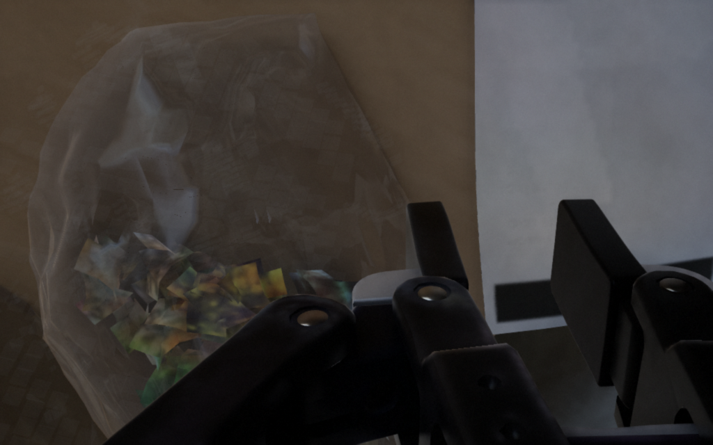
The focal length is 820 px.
How far off is the spot at pixel (433, 41) from the fingertips in each gripper direction?
It needs 0.001 meters to the left, 0.019 meters up and 0.121 meters forward.
Sideways move to line up with the spot at pixel (496, 177), please.
Roughly 0.024 meters to the right.
Tell me the gap between the fingertips and the spot at pixel (484, 170).
0.124 meters, roughly.
How far forward of the tool tip is the spot at pixel (496, 177), along the tool axis?
0.120 meters.
